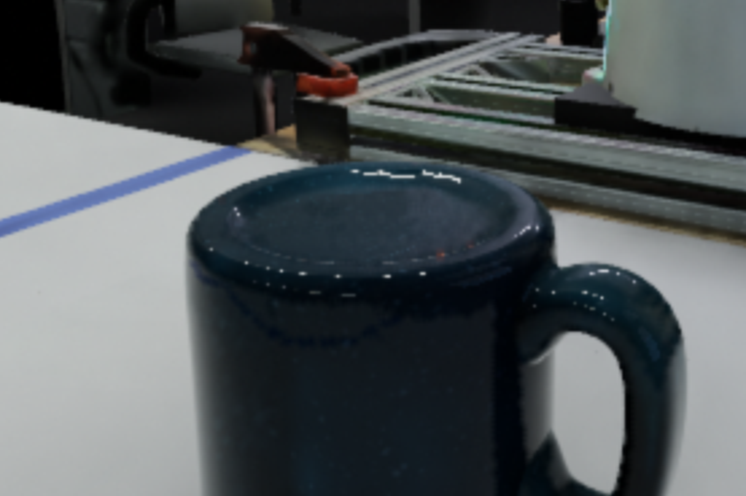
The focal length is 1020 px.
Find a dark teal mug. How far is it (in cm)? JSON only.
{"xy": [389, 459], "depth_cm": 23.0}
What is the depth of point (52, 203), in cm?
55.7
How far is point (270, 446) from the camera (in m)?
0.234
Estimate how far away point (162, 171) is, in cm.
61.3
